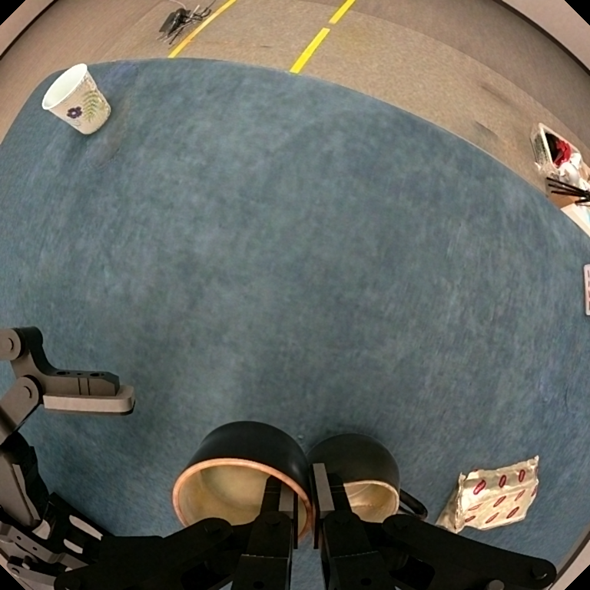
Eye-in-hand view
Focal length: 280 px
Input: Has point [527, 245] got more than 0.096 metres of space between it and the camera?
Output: Yes.
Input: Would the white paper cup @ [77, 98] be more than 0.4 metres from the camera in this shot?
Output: No.
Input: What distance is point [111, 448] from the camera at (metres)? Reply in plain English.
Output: The depth is 0.225 metres.
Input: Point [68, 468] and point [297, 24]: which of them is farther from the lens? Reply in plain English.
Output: Point [297, 24], by depth.
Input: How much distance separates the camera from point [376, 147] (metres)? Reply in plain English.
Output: Point [376, 147] sits about 0.245 metres away.
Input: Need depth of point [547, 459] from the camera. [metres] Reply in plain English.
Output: Looks like 0.220 metres.
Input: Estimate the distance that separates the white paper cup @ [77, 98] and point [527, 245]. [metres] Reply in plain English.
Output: It's about 0.549 metres.
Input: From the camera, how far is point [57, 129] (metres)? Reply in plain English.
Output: Close to 0.252 metres.
